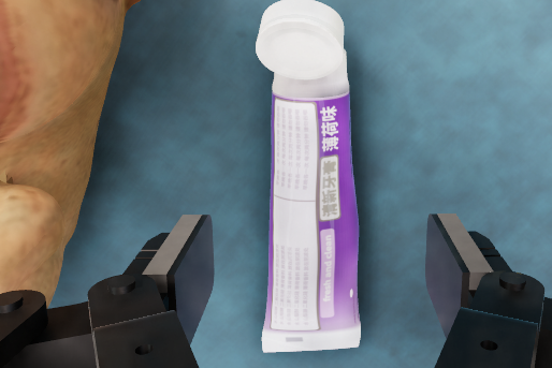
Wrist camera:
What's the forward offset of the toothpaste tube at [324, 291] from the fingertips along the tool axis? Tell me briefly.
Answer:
97 mm forward.
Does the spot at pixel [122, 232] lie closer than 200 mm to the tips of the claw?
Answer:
Yes.
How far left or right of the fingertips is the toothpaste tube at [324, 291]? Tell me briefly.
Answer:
Close to 1 mm right.
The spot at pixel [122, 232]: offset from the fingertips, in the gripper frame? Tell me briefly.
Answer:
It's 97 mm left, 44 mm down and 120 mm forward.
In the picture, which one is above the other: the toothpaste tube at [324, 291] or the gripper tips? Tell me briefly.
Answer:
In the picture, the gripper tips are above the toothpaste tube at [324, 291].
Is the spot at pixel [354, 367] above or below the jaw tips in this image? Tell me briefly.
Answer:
In the image, the spot at pixel [354, 367] is below the jaw tips.
